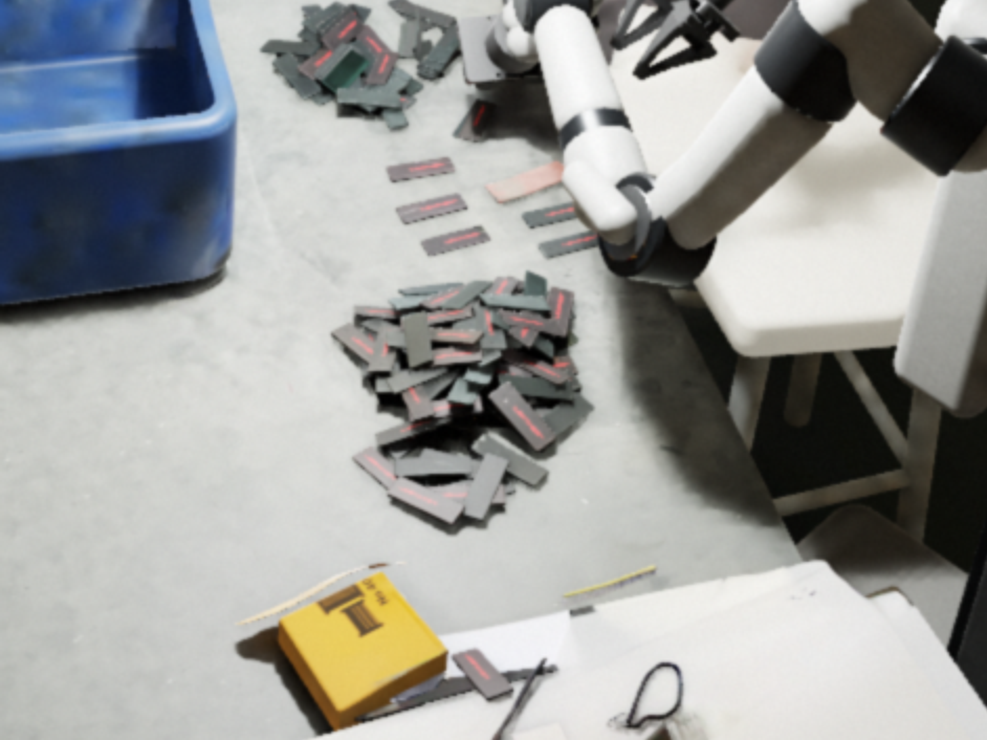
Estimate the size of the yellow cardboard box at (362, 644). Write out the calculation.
Actual span: about 9.8 cm
Edge pixels: (303, 681), (416, 612)
Apparent span = sqrt((416 - 303)^2 + (681 - 612)^2) = 132 px
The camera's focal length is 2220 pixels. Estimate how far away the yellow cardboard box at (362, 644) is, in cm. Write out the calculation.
Distance = focal length * actual span / apparent span = 2220 * 9.8 / 132 = 164.8 cm
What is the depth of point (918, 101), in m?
1.667
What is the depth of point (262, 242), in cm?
205.2
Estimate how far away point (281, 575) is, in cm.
174.5
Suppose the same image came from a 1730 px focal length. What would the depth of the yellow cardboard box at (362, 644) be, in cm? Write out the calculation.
Distance = focal length * actual span / apparent span = 1730 * 9.8 / 132 = 128.4 cm
